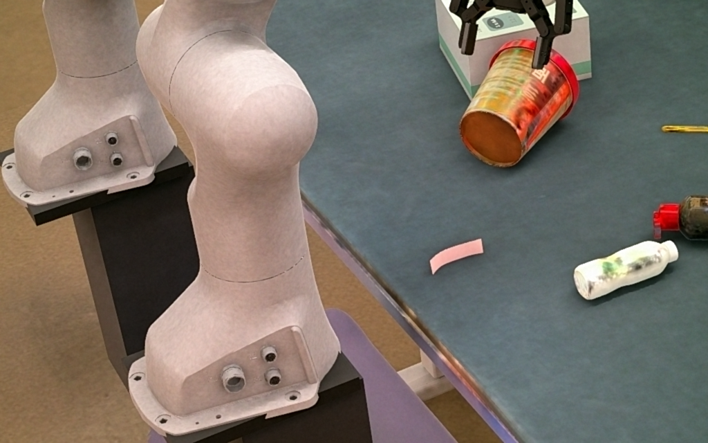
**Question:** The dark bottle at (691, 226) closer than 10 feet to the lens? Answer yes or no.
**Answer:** Yes.

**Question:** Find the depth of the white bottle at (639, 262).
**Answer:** Roughly 6.1 feet.

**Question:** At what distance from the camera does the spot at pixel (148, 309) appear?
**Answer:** Roughly 7.4 feet.

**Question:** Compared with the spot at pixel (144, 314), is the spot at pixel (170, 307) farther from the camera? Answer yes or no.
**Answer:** No.

